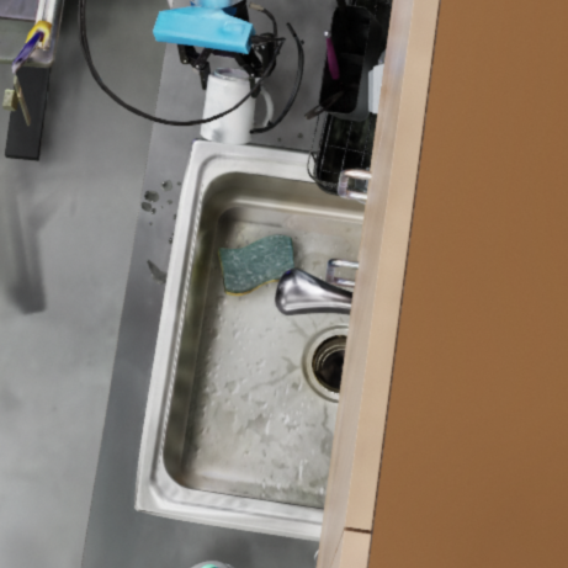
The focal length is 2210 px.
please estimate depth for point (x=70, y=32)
4.18 m

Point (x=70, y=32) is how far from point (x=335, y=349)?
1.12 m

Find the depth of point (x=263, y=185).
3.30 m

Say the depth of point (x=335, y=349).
3.35 m

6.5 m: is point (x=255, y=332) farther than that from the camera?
nope

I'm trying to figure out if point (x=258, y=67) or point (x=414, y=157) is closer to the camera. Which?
point (x=414, y=157)

